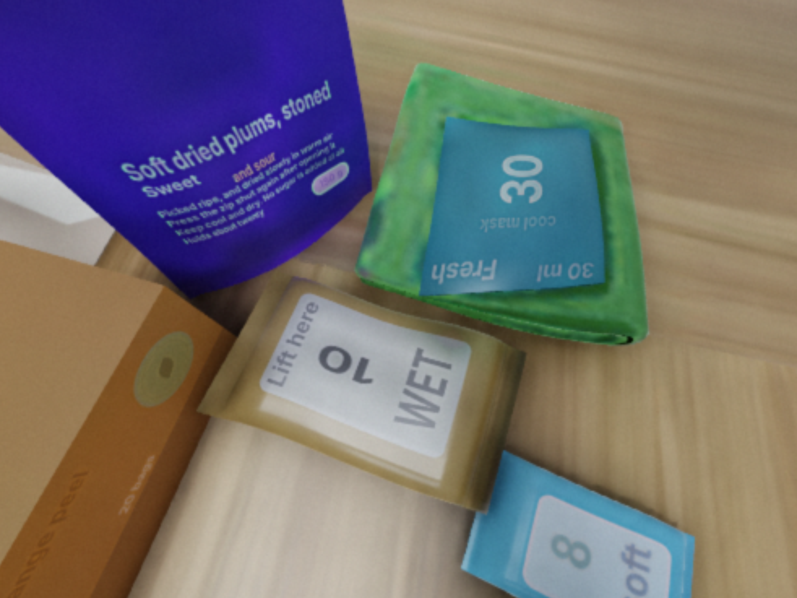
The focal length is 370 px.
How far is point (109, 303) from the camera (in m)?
0.12
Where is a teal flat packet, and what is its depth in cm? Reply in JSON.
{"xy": [486, 210], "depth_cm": 19.0}
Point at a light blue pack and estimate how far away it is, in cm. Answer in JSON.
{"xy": [575, 566], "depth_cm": 14.6}
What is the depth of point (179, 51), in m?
0.12
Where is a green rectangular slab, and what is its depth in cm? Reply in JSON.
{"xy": [604, 320], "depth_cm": 17.8}
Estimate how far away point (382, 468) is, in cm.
14.6
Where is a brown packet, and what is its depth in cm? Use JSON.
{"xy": [349, 359], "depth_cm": 15.8}
